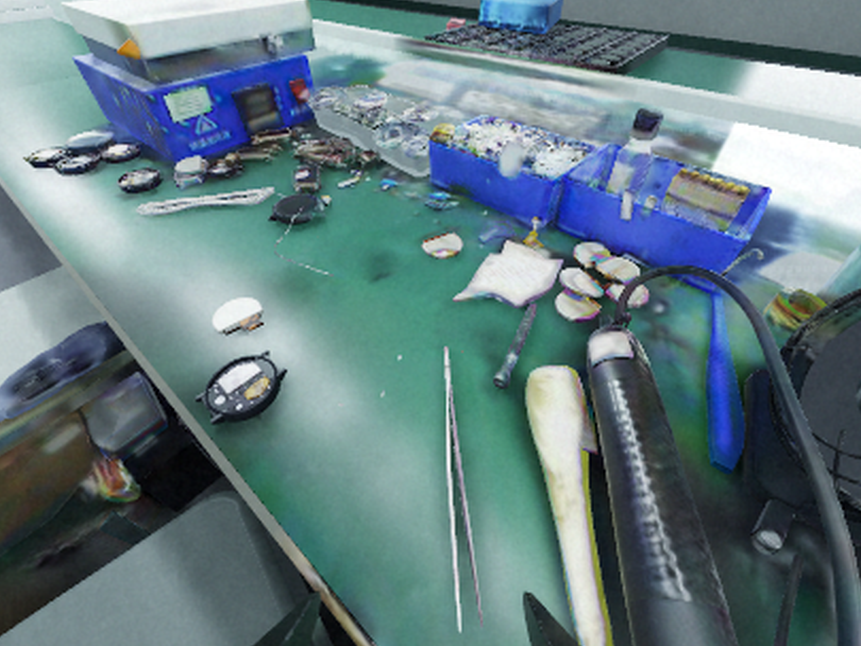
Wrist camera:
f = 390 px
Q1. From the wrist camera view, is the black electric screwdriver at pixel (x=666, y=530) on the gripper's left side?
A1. nope

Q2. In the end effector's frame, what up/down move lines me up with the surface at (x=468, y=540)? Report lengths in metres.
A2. The gripper's vertical error to the surface at (x=468, y=540), expressed in its own frame, is 0.014m down.

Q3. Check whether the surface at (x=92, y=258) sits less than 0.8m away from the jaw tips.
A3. yep

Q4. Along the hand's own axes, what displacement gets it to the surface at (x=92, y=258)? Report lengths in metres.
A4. Shift 0.299m to the left, 0.138m up and 0.203m forward.

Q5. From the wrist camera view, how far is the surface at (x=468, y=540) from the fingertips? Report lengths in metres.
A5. 0.062m away.

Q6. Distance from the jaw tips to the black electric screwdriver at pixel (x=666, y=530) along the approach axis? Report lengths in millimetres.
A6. 34mm.

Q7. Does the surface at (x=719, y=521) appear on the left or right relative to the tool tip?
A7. The surface at (x=719, y=521)? right.

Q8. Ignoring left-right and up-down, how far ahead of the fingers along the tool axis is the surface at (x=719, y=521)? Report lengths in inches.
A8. Something like 2.8in.

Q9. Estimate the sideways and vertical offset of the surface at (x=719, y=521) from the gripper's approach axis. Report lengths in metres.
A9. Shift 0.142m to the right and 0.013m down.

